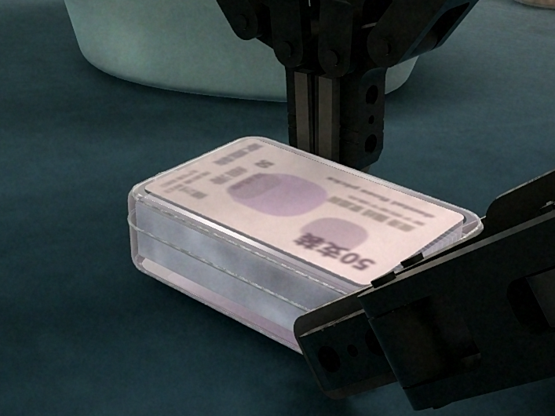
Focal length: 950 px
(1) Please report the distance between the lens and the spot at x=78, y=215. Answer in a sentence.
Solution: Looking through the camera, the spot at x=78, y=215 is about 31.9 centimeters away.
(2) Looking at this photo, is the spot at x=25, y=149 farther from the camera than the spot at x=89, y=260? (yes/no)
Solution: yes
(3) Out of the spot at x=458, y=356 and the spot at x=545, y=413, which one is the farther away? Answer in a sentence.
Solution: Comparing the spot at x=545, y=413 and the spot at x=458, y=356, the more distant object is the spot at x=545, y=413.
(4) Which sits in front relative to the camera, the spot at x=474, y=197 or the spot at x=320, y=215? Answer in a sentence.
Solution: Checking the spot at x=474, y=197 against the spot at x=320, y=215, the one with less depth is the spot at x=320, y=215.
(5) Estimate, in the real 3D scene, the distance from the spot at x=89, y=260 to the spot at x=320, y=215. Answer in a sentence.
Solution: Going straight from the spot at x=89, y=260 to the spot at x=320, y=215 covers 7.7 centimeters.
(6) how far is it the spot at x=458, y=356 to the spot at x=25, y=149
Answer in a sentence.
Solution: Measured point to point, the spot at x=458, y=356 and the spot at x=25, y=149 are 23.6 centimeters apart.
